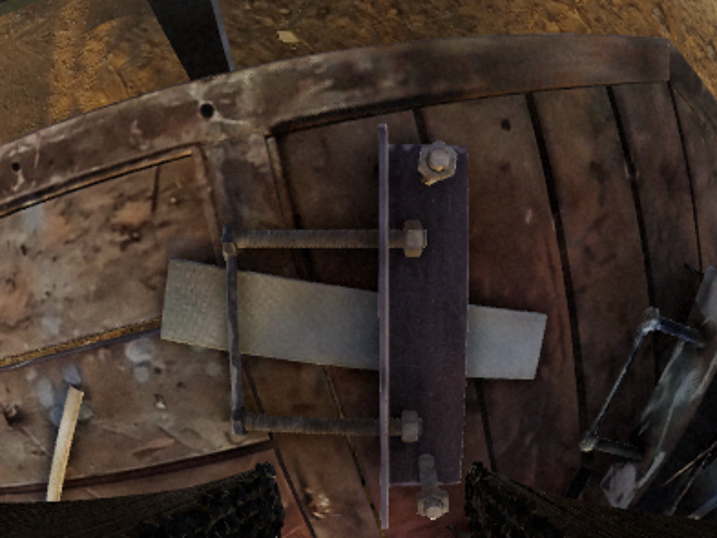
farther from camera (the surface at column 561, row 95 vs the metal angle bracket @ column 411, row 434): the surface at column 561, row 95
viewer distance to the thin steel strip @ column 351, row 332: 19.4 centimeters
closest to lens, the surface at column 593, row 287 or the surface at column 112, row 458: the surface at column 112, row 458
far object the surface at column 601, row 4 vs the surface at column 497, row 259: the surface at column 601, row 4
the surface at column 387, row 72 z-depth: 19.2 centimeters
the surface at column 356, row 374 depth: 20.3 centimeters
